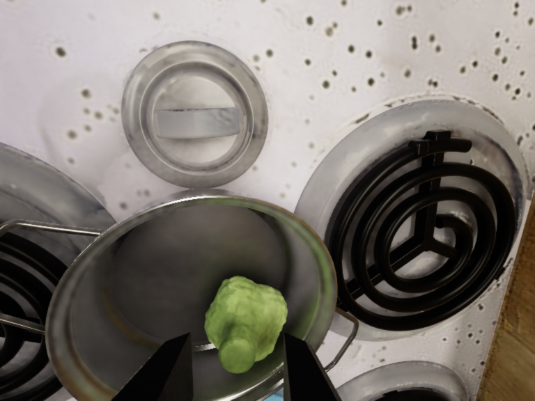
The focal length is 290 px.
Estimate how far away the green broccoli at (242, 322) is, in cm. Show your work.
Real size ≈ 3.6 cm
Edges: (223, 368), (260, 284)
Size in pixels = sqrt((260 - 223)^2 + (368 - 284)^2) = 92 px
Depth = focal length * real size / size in pixels = 290 * 3.6 / 92 = 11.3 cm
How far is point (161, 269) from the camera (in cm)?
12.5
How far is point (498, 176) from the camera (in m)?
0.151
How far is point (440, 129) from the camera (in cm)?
12.9
